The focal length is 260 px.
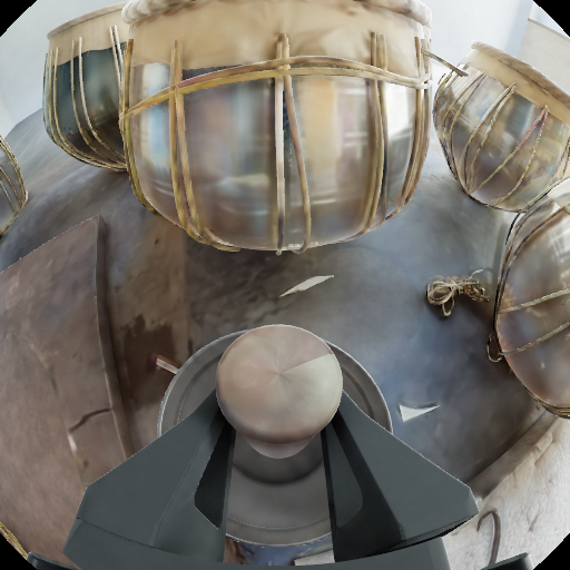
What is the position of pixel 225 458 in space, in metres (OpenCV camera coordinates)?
(-0.022, 0.064, 0.079)

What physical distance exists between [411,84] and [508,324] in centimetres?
25.3

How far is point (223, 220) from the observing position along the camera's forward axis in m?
0.183

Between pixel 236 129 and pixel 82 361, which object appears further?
pixel 82 361

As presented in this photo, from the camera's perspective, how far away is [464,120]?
11.34 inches

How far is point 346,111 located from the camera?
0.128 meters

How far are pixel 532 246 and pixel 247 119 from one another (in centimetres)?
27.7

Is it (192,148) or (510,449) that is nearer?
(192,148)

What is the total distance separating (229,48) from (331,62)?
55mm

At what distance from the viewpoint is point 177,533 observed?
0.106 feet

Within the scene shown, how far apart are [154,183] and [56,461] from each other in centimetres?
33.9

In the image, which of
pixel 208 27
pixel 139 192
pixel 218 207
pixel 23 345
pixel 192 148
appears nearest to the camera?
pixel 208 27

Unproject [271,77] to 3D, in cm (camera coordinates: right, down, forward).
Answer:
(-0.7, -11.0, 10.7)

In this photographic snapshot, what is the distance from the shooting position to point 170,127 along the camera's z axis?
131mm

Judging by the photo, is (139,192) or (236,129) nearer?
(236,129)

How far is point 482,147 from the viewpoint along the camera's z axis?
0.285 m

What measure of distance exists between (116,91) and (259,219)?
1.200 ft

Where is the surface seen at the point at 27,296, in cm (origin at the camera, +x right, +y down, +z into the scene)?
(-42.0, 1.9, 27.5)

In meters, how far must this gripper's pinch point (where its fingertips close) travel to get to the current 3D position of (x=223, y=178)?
0.127

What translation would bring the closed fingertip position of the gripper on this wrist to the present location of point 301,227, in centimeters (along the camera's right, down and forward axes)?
(1.5, -8.4, 8.2)

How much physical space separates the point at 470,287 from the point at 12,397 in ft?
2.280

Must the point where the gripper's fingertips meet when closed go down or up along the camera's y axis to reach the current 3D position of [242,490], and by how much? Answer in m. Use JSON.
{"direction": "down", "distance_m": 0.124}

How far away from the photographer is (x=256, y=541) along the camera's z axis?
83 mm

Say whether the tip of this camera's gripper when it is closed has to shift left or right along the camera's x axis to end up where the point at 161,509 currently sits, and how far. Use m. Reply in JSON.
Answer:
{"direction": "left", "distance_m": 0.020}

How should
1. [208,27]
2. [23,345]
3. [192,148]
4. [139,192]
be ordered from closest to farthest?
[208,27] → [192,148] → [139,192] → [23,345]

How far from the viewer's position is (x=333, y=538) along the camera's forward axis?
2.44 inches

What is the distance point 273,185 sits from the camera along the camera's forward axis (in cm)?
15.7
